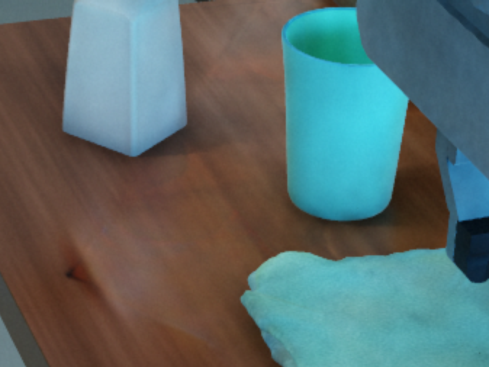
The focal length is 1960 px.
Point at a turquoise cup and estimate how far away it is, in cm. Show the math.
Pixel: (356, 106)
Opposite edges: (342, 7), (351, 220)
Size in pixels = √((351 - 342)² + (220 - 7)²) = 213 px
Real size ≈ 7.8 cm
Distance = focal length · real size / size in pixels = 1960 · 7.8 / 213 = 71.8 cm
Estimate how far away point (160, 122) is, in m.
0.76
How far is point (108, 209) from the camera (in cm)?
71.3
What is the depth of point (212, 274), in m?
0.68
